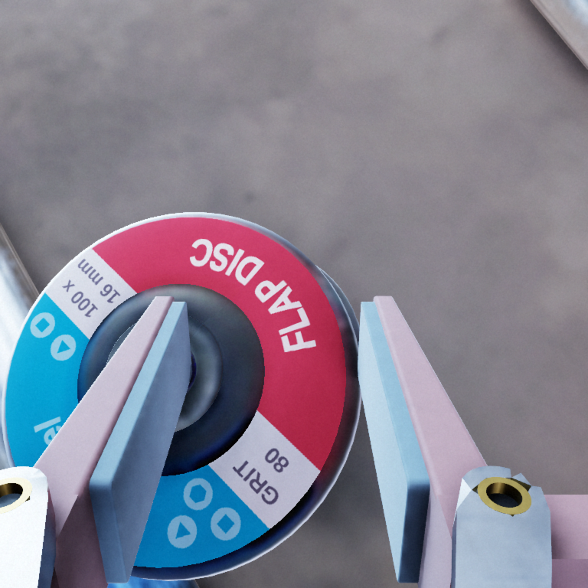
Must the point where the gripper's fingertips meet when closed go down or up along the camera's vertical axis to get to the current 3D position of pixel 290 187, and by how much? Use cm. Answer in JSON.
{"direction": "up", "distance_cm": 5.8}

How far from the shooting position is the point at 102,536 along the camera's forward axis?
0.262 ft

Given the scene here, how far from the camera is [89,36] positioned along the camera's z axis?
296 millimetres

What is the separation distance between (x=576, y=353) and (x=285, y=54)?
18.9 centimetres

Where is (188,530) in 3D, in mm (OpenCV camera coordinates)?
(-23, 53, 127)

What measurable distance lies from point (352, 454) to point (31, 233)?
17.7 cm

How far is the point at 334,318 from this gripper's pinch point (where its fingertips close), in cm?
1.6

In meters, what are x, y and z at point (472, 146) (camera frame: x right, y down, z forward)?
(0.079, -0.065, 0.251)

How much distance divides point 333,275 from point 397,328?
0.415 ft

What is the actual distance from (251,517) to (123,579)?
1.82 inches

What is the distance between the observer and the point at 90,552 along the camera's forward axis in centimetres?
7.7

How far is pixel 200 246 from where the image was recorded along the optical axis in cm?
14.9

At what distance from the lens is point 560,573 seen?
0.06 metres

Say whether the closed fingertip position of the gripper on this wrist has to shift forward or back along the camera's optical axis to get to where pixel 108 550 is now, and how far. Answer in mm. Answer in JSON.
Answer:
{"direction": "back", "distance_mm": 53}

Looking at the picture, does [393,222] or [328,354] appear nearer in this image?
[328,354]

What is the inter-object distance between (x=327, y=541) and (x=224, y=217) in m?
0.13

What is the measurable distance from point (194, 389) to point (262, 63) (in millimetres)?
199

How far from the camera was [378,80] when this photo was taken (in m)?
0.27

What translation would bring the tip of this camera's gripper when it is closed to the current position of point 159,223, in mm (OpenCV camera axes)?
(-31, -29, 18)

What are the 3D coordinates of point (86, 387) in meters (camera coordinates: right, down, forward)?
(-0.051, 0.023, 0.139)

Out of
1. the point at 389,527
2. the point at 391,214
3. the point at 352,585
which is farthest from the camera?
the point at 391,214

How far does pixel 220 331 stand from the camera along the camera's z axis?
0.447 ft

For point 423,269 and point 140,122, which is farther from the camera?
point 140,122

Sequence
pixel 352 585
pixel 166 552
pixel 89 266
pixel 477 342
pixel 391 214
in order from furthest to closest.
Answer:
pixel 391 214 → pixel 477 342 → pixel 352 585 → pixel 89 266 → pixel 166 552

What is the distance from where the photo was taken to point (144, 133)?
0.27 metres

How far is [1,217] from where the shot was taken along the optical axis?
0.883 ft

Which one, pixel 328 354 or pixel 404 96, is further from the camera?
pixel 404 96
